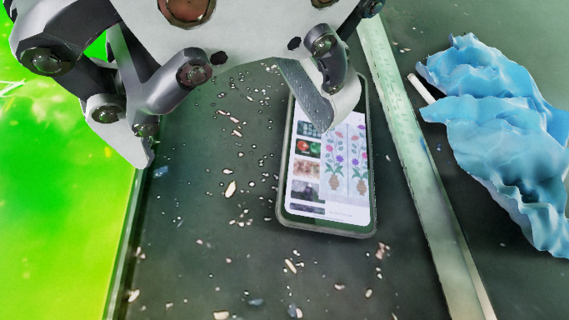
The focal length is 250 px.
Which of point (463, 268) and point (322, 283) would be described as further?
point (463, 268)

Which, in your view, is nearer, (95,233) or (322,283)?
(95,233)

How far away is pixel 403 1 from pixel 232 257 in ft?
1.340

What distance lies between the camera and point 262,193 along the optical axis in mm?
189

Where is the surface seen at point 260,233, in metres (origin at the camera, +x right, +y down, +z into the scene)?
(-0.018, 0.053, 0.176)

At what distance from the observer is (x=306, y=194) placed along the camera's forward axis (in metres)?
0.186

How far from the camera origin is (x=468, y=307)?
0.185 metres

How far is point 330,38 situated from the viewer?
0.079m

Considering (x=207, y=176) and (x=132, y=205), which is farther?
(x=207, y=176)

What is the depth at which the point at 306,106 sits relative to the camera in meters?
0.143

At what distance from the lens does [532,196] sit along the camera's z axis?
21.5 centimetres

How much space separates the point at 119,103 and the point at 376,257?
0.190 meters

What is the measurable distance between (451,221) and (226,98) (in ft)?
0.733

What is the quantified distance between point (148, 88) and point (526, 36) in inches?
21.85

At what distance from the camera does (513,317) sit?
0.640 feet

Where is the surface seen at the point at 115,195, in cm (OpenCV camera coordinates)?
(-11.1, 2.3, 15.6)

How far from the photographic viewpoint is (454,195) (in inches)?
9.11

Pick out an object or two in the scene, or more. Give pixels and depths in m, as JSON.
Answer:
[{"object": "blue cloth", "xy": [531, 146], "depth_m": 0.211}, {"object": "long ruler", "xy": [477, 284], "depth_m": 0.197}, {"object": "white chalk stick", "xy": [427, 98], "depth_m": 0.272}]
